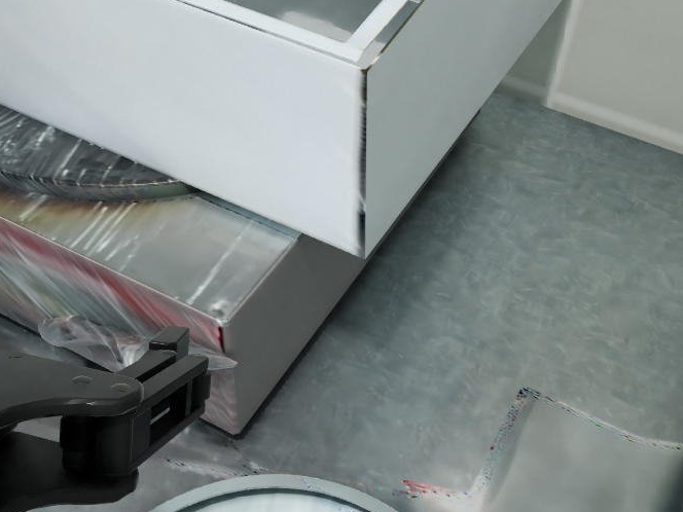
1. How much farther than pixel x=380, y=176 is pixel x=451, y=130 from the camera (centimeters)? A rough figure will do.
9 centimeters
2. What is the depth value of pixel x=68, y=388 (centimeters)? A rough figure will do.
19 centimeters
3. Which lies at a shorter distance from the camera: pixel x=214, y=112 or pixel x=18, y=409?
pixel x=18, y=409
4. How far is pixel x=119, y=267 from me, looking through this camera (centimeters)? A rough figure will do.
47 centimeters
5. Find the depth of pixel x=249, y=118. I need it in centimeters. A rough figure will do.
44 centimeters
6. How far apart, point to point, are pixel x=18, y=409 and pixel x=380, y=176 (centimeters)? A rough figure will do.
29 centimeters
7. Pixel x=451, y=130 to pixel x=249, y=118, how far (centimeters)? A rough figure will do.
15 centimeters
